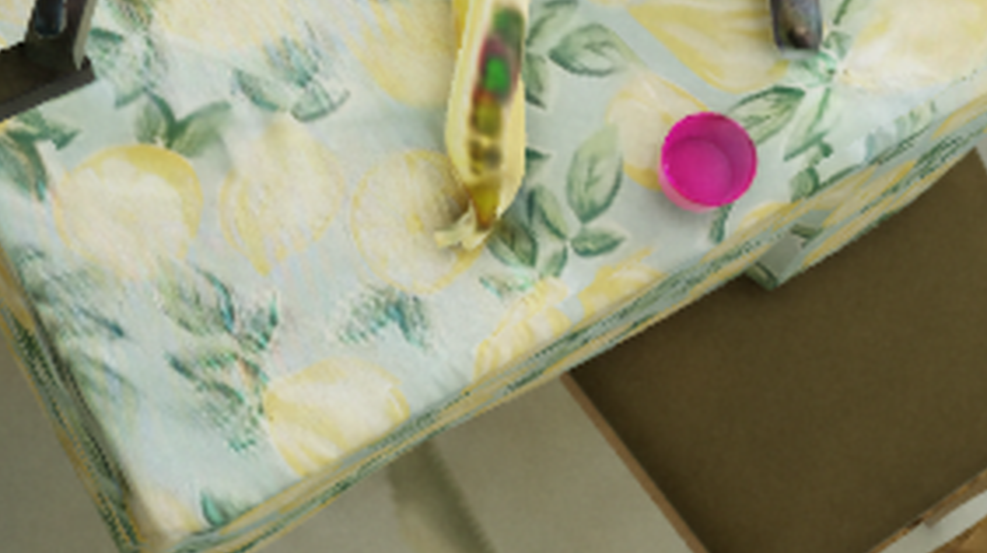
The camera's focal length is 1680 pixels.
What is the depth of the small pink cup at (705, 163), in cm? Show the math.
Real span: about 6.1 cm
Edges: (670, 199), (741, 128)
Apparent span = sqrt((741 - 670)^2 + (199 - 128)^2) = 100 px
Distance from the camera = focal length * real span / apparent span = 1680 * 6.1 / 100 = 102.5 cm
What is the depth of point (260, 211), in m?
0.928
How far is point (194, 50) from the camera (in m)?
0.941
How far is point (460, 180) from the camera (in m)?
0.928
